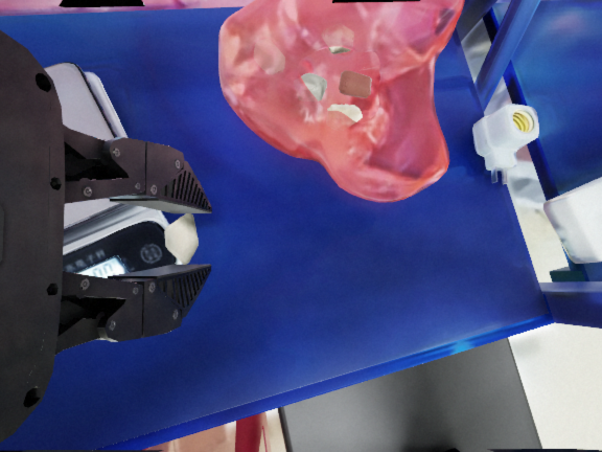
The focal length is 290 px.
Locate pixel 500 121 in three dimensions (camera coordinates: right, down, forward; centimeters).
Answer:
(20.4, -10.7, 30.2)

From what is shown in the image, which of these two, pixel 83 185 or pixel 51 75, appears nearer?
pixel 83 185

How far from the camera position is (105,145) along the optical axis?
10.7cm

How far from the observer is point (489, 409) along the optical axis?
2.210 feet

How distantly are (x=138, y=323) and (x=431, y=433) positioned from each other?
75.1cm

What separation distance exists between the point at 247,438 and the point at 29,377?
68.3cm

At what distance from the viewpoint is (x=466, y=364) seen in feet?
2.241

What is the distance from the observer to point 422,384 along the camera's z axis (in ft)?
2.160

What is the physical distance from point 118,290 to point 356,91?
0.923 feet

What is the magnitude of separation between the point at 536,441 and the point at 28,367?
3.209 ft

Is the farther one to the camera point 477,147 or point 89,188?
point 477,147

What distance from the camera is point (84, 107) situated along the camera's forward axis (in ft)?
0.753

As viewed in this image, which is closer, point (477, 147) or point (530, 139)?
point (530, 139)

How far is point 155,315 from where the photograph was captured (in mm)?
135

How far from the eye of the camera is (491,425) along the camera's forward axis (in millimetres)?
668

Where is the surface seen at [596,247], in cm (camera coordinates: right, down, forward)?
(29.9, 2.1, 29.9)

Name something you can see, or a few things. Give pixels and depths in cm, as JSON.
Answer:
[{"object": "white plug", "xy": [490, 131], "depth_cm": 31.2}]

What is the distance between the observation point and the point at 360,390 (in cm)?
63.4
